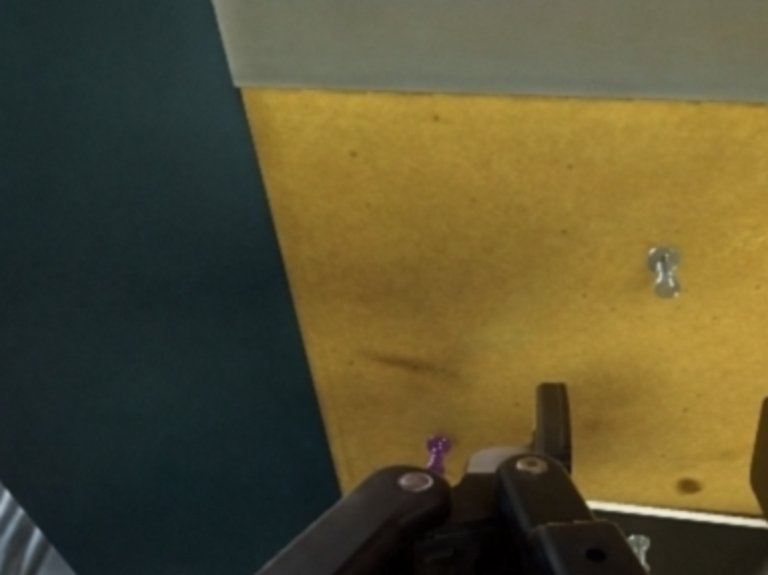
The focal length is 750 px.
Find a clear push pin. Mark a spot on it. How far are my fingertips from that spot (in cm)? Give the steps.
Where the fingertips would meet: pixel (657, 428), depth ≈ 16.9 cm
Clear push pin: pixel (666, 257), depth ≈ 20.0 cm
Ahead = object depth − fingertip depth = 20.0 − 16.9 = 3.1 cm
Right of the fingertips ≈ 1.0 cm
Down from the fingertips ≈ -4.3 cm
Straight-line distance = √(ahead² + right² + down²) = √(3.1² + 1.0² + (-4.3)²) = 5.4 cm
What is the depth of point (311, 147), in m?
0.19
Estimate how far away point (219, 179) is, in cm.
21.5
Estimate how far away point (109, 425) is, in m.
0.30
